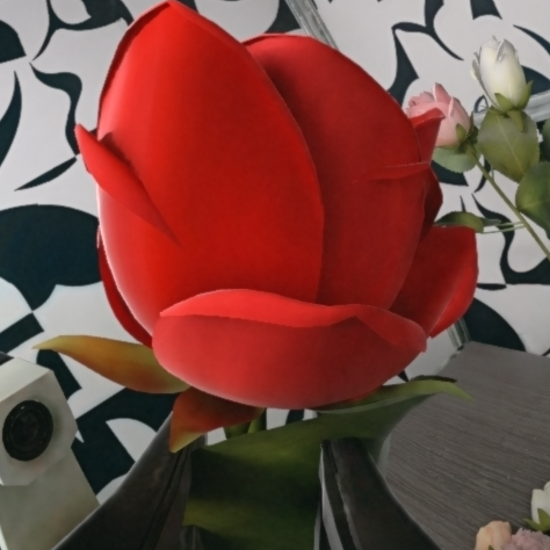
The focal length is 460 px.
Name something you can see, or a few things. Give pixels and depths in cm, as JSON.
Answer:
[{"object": "red flower", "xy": [254, 244], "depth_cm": 4.8}]

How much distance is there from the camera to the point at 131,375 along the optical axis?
7.7 centimetres

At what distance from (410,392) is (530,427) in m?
0.626

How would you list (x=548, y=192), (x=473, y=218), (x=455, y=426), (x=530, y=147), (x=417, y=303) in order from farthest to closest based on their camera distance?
1. (x=455, y=426)
2. (x=473, y=218)
3. (x=530, y=147)
4. (x=548, y=192)
5. (x=417, y=303)

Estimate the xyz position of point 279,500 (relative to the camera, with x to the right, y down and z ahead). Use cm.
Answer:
(0.1, 4.4, 8.4)

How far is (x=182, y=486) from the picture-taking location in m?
0.067

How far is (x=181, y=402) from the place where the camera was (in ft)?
0.214

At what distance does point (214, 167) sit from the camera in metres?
0.045

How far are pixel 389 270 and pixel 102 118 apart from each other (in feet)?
0.142

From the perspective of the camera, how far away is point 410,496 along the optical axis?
57.2 centimetres

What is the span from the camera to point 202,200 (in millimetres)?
46

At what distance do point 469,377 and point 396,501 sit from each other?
765 millimetres

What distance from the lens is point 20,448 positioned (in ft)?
0.400

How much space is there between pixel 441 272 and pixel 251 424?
0.151ft

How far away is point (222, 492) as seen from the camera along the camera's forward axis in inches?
3.14

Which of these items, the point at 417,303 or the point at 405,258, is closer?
the point at 405,258

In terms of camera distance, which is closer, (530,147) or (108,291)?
(108,291)

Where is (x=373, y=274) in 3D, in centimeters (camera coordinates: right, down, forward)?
(1.3, 0.0, 6.1)
